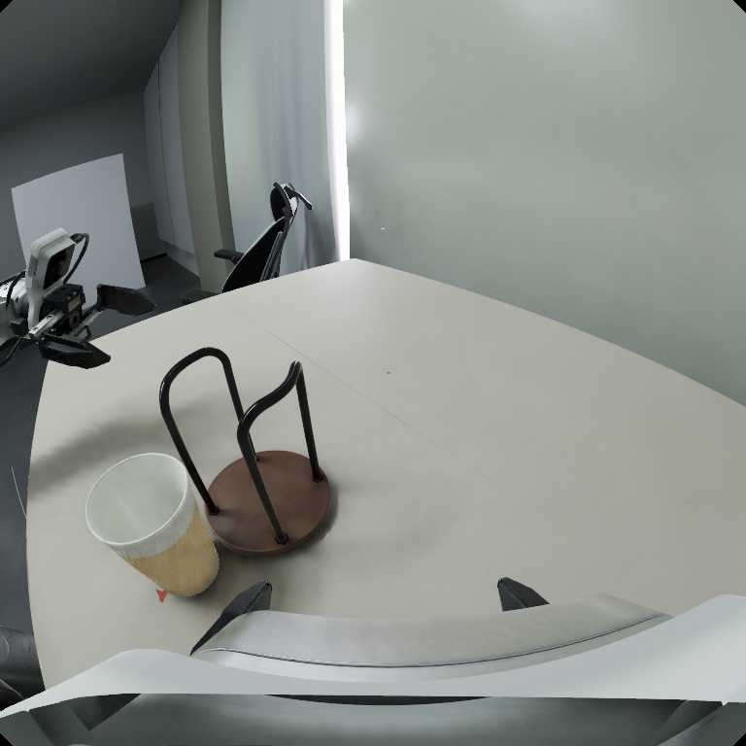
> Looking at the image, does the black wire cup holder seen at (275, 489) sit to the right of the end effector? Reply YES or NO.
NO
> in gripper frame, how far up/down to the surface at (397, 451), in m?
Move the gripper 0.032m down.
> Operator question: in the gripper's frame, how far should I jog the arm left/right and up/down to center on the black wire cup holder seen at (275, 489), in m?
You'd move 0.082m left and 0.043m down.
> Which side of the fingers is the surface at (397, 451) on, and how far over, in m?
0.019m right, approximately.
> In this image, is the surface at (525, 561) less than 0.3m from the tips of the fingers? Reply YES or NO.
YES
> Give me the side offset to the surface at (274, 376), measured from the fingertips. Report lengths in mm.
About 126mm left.
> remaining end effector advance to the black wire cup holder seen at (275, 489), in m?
Something like 0.149m.
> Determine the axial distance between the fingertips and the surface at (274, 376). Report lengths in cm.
Close to 32.5cm.
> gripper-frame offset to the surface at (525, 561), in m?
Go 0.104m right, 0.072m down and 0.087m forward.
